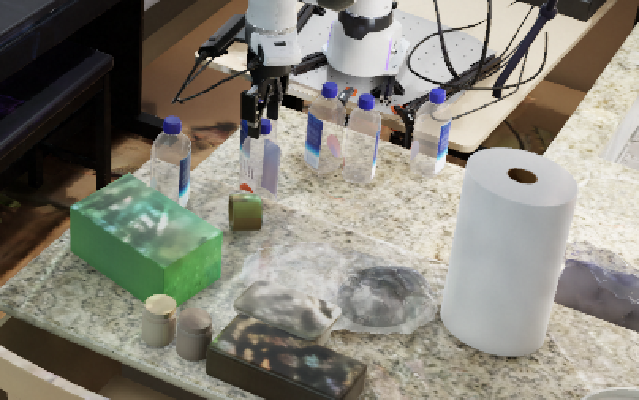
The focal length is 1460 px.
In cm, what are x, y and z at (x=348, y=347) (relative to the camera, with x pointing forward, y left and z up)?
(224.1, -4.5, -22.5)

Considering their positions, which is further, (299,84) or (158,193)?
(299,84)

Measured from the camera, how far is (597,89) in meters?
3.21

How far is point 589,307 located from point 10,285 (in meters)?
0.93

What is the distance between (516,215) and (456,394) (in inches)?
11.25

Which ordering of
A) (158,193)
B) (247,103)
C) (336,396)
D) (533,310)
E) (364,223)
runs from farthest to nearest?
1. (364,223)
2. (247,103)
3. (158,193)
4. (533,310)
5. (336,396)

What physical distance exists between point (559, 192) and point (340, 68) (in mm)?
1197

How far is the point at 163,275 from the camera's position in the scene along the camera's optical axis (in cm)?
221.2

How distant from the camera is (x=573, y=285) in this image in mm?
2396

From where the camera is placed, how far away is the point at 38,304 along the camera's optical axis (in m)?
2.25

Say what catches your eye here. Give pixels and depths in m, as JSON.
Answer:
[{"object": "green box", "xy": [176, 258], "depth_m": 2.228}, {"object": "piano bench", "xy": [65, 71], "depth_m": 3.770}, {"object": "white paper towel roll", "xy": [511, 275], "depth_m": 2.165}]

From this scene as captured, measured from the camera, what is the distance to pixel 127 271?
7.460 ft

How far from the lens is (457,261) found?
222.2 centimetres

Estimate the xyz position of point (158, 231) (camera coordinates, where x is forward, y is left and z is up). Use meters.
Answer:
(2.283, 0.251, -0.050)

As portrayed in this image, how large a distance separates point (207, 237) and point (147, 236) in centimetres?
9.4

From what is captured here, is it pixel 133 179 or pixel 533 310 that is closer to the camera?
pixel 533 310

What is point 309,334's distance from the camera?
2168mm

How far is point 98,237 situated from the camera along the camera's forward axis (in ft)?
7.53
